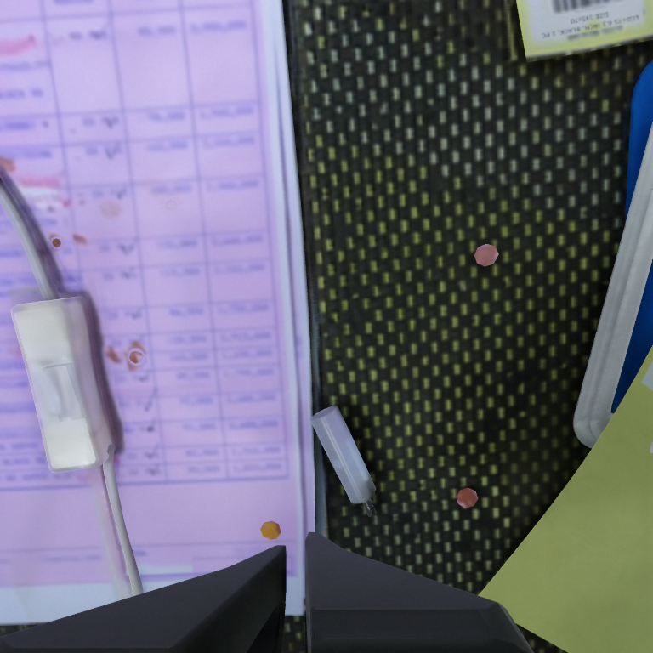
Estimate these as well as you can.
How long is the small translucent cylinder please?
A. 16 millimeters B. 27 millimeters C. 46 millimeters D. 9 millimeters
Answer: C
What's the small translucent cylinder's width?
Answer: 11 millimeters
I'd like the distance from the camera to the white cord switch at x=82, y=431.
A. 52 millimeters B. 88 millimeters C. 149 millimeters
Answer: C
